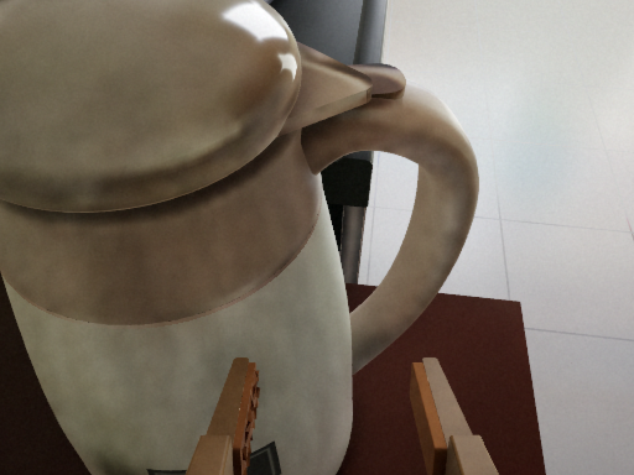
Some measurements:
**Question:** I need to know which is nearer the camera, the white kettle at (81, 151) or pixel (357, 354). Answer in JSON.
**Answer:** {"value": "white kettle at (81, 151)"}

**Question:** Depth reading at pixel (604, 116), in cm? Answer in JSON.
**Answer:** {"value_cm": 161.2}

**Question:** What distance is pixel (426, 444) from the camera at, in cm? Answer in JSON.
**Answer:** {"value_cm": 14.1}

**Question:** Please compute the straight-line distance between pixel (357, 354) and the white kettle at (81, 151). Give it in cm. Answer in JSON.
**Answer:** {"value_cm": 19.9}

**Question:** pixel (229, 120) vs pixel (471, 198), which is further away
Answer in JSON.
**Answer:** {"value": "pixel (471, 198)"}

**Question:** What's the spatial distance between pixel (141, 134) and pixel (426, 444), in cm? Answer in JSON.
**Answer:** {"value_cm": 10.2}

